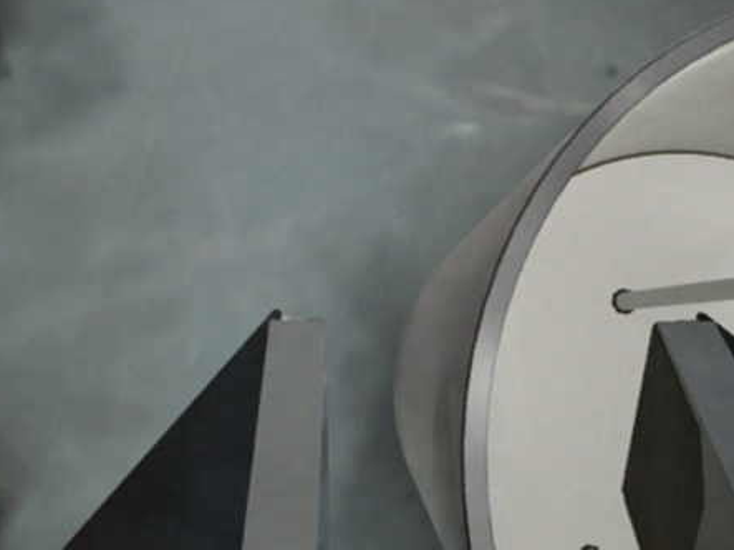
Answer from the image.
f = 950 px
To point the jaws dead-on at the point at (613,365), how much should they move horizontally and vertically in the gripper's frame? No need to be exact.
3 cm to the right; 4 cm down

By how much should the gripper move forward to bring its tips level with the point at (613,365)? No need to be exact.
6 cm

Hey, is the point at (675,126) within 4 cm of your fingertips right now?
no

